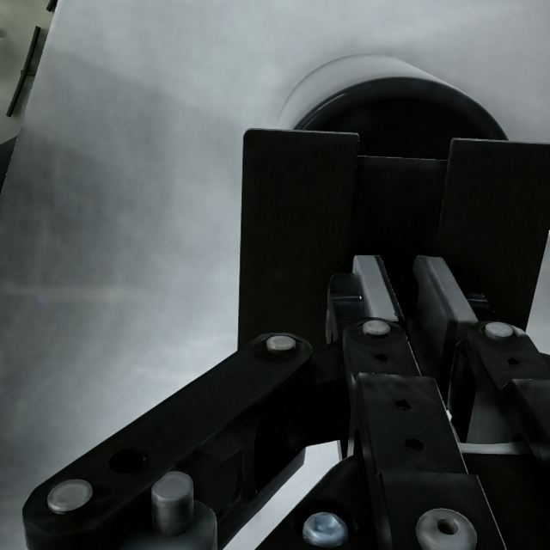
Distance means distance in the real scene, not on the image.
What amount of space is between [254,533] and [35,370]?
0.531 ft

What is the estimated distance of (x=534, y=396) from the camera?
10.1cm

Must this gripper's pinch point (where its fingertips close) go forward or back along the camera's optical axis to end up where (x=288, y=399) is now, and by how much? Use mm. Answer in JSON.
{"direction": "back", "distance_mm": 55}

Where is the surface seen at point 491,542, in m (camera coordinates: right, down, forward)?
(0.023, 0.029, 0.071)

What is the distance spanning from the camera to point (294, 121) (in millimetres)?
214

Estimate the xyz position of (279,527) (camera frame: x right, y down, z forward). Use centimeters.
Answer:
(0.1, 3.2, 8.4)

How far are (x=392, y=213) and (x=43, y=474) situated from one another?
302 mm

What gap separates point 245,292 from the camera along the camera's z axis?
6.84 inches

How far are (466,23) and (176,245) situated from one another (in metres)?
0.166

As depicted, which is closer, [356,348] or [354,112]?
[356,348]

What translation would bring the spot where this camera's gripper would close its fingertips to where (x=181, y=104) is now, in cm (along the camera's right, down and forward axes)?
(-7.3, -8.2, 12.5)

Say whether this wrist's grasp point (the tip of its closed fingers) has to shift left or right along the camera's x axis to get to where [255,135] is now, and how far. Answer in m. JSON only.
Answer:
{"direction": "left", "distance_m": 0.035}

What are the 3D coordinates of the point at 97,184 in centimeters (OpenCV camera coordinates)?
(-8.4, -4.3, 31.3)

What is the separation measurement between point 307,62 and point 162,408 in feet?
0.728

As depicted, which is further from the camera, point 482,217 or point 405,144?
point 405,144

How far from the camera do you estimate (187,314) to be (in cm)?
33.9

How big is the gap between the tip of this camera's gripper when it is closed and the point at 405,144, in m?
0.058

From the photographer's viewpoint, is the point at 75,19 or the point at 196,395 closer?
the point at 196,395

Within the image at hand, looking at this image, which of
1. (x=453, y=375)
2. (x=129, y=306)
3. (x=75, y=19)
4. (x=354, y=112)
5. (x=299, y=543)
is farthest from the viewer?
(x=129, y=306)

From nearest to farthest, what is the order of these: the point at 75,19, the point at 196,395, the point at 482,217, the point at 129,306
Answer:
the point at 196,395 < the point at 482,217 < the point at 75,19 < the point at 129,306

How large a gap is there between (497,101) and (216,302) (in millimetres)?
164

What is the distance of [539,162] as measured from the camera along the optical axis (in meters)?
0.158

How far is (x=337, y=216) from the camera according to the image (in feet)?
0.540

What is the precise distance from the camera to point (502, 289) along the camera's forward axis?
17.2 centimetres

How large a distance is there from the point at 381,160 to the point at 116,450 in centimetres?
9.8

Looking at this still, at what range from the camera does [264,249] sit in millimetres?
169

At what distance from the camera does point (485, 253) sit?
16.8 cm
